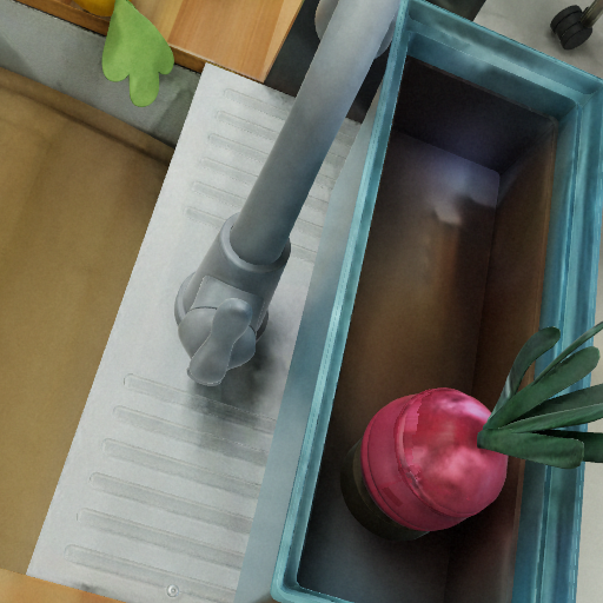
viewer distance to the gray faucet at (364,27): 0.319 m
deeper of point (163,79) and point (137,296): point (163,79)
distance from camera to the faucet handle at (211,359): 0.404 m
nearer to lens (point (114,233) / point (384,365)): point (384,365)
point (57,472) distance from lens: 0.518 m
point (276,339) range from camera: 0.490 m
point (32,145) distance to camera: 0.599 m
